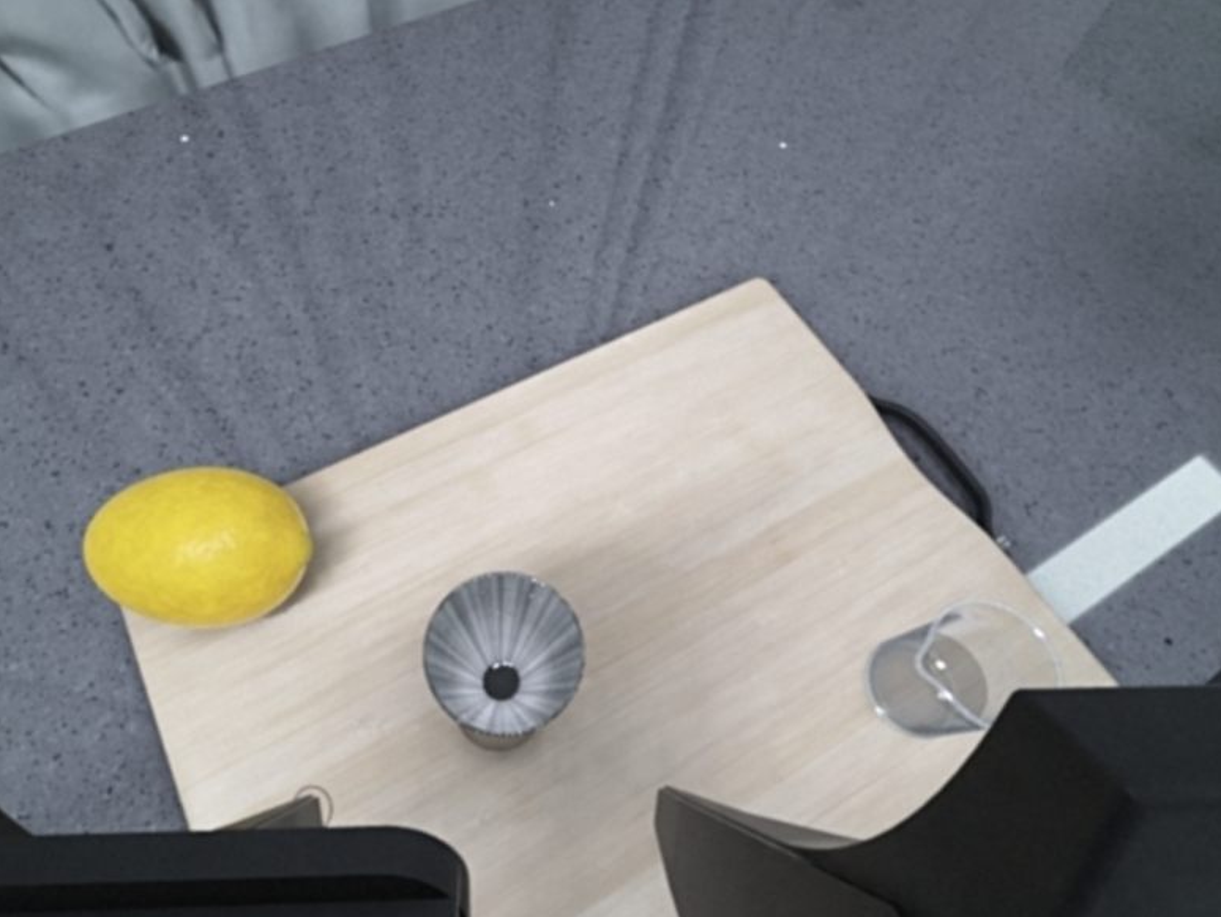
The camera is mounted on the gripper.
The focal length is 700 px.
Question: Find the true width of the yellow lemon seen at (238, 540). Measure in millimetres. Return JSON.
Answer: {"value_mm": 87}

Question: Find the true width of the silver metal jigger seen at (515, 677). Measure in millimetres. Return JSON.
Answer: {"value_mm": 46}

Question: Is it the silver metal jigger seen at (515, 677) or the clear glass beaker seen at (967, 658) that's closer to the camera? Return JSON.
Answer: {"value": "silver metal jigger"}

